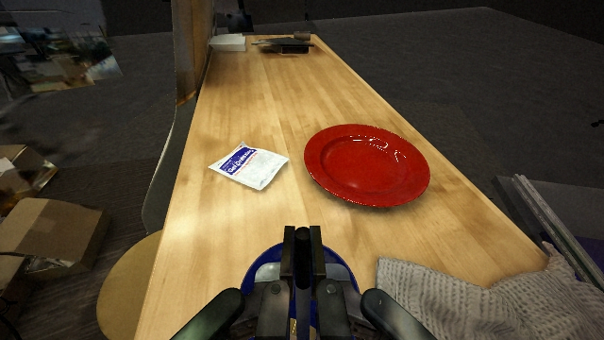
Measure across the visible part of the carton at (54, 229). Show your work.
Actual span: about 41.3 cm
Edge pixels: (46, 280), (59, 200)
Span in pixels = sqrt((59 - 46)^2 + (280 - 200)^2) = 81 px
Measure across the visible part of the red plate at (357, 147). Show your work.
Actual span: about 25.3 cm
Edge pixels: (304, 150), (429, 181)
Span in pixels = sqrt((429 - 304)^2 + (181 - 150)^2) = 129 px
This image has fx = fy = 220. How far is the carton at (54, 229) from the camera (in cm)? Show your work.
Depth = focal length * actual span / span in pixels = 220 * 41.3 / 81 = 112.2 cm
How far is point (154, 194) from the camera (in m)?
1.110
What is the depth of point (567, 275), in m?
0.302
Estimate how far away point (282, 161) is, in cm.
46.5
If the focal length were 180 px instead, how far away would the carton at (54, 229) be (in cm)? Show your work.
Depth = focal length * actual span / span in pixels = 180 * 41.3 / 81 = 91.8 cm
